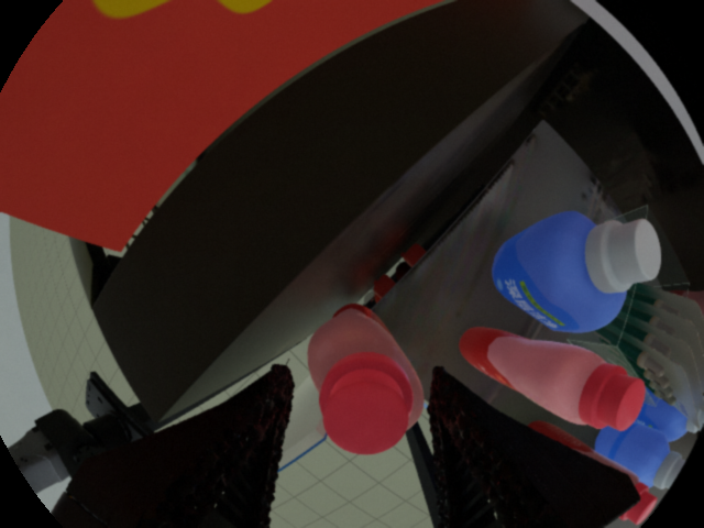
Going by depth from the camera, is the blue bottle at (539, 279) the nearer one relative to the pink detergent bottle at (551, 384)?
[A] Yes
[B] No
B
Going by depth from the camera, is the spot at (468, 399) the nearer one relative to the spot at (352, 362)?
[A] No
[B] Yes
B
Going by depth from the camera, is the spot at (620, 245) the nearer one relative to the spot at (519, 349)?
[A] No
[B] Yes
B
